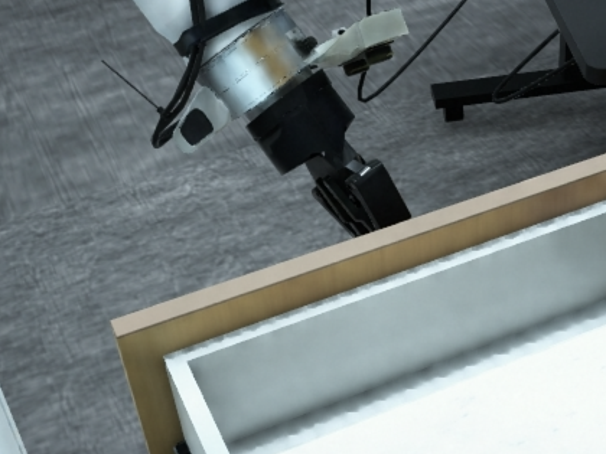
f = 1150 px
Guess how far the spot at (559, 149) is from the lens. 91.4 in from the camera.
How far into the scene is the spot at (287, 358), counting from the camera? Depth: 32.5 in.
Is the distance from the camera to the spot at (106, 179) greater than the distance to the spot at (23, 402)? (Y/N) Y.
How far apart, point to point, are the spot at (561, 332) and the spot at (23, 402)? 48.7 in or so.
Along the viewing direction, how far away is the spot at (511, 202)? 33.1 in from the camera.
What's the distance to the spot at (561, 332) from the camera position? 35.5 in.
Distance of the spot at (182, 25) from the lens? 33.8 in or so.
